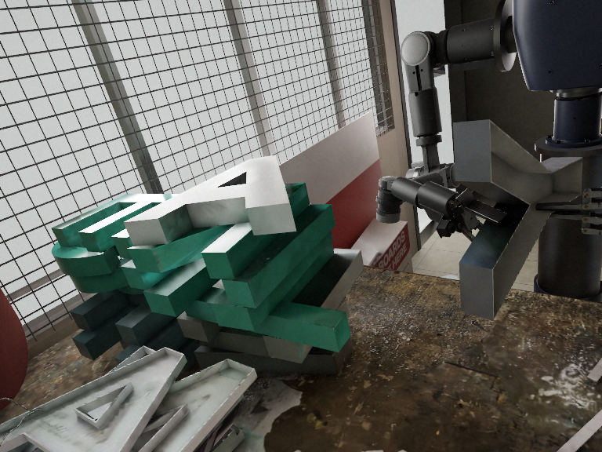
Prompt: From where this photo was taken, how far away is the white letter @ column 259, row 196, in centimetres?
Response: 69.2

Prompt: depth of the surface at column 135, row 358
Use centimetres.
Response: 84.3

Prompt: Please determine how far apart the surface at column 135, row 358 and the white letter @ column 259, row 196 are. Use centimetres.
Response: 45.7

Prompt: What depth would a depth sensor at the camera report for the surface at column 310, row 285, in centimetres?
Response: 87.2

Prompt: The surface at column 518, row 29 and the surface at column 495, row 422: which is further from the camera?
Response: surface at column 518, row 29

